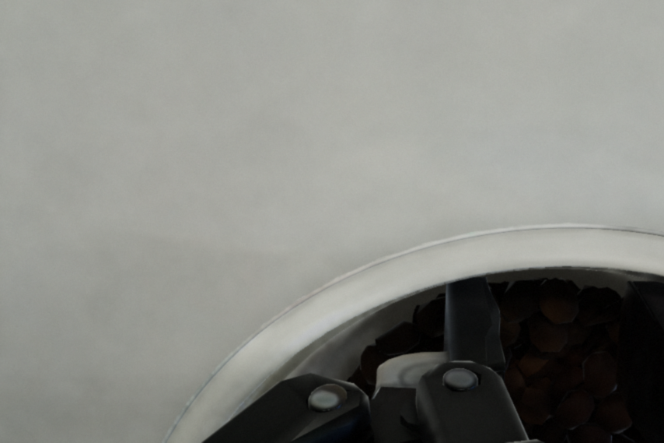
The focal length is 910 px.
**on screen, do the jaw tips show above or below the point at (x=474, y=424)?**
Above.

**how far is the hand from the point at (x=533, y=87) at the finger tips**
5.3 cm.

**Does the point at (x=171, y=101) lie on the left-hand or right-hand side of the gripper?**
Left.

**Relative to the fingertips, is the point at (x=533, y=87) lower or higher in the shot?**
Higher.

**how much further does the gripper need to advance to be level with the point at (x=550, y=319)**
0.6 cm.

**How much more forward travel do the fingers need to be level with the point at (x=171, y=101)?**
3.6 cm.

